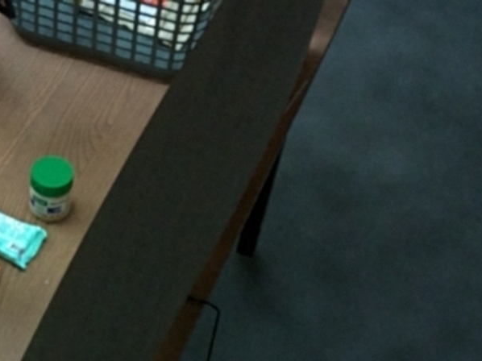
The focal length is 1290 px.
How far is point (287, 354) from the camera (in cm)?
284.4
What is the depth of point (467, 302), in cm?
296.8
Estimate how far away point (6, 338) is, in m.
1.906
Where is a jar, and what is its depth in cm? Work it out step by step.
Pixel: (54, 209)
Edges: (29, 203), (69, 205)
Span in the image = sqrt((69 - 29)^2 + (205 - 203)^2) = 40 px
Real span: about 6.5 cm
Depth = focal length * real span / span in the image = 1290 * 6.5 / 40 = 209.6 cm
